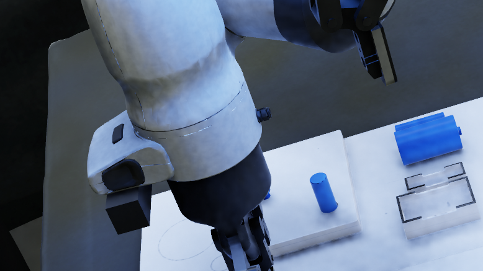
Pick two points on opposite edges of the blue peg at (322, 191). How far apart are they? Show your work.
Real size ≈ 3.9 cm
Edge pixels: (316, 173), (330, 211)
Apparent size = √((330 - 316)² + (211 - 173)²) = 40 px
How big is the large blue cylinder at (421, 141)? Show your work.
Real size ≈ 6.2 cm
Edge pixels: (398, 149), (461, 130)
Apparent size = √((461 - 398)² + (149 - 130)²) = 66 px
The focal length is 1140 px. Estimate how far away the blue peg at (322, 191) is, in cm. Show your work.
Distance = focal length · real size / apparent size = 1140 · 3.9 / 40 = 111.2 cm
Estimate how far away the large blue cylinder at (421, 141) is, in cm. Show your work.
Distance = focal length · real size / apparent size = 1140 · 6.2 / 66 = 107.1 cm
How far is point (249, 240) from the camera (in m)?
0.855
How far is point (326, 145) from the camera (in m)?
1.130
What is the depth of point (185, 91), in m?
0.776
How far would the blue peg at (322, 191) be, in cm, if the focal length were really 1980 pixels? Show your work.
Distance = focal length · real size / apparent size = 1980 · 3.9 / 40 = 193.1 cm
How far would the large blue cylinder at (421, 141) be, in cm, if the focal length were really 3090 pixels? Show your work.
Distance = focal length · real size / apparent size = 3090 · 6.2 / 66 = 290.3 cm
